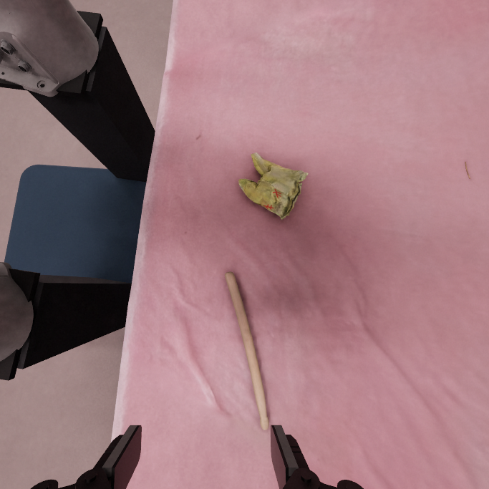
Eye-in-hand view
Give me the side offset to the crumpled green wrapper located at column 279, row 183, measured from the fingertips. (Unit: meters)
Right: 0.100 meters.
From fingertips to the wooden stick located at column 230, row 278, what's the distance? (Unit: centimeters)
~22.5 centimeters.
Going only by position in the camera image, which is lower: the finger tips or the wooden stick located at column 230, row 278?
The finger tips.
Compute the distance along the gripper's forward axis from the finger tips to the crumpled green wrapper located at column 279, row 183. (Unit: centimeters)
~17.9 centimeters.
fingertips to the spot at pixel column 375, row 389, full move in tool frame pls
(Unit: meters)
Right: 0.248 meters; down: 0.063 meters; forward: 0.206 meters.
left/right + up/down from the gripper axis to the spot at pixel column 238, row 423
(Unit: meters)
Right: 0.035 meters; down: 0.114 meters.
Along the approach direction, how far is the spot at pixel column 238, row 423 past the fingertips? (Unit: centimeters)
~20.7 centimeters.
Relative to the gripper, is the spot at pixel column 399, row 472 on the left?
No.
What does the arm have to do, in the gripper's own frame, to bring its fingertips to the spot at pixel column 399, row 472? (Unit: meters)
Right: 0.274 meters; down: 0.180 meters; forward: 0.204 meters.
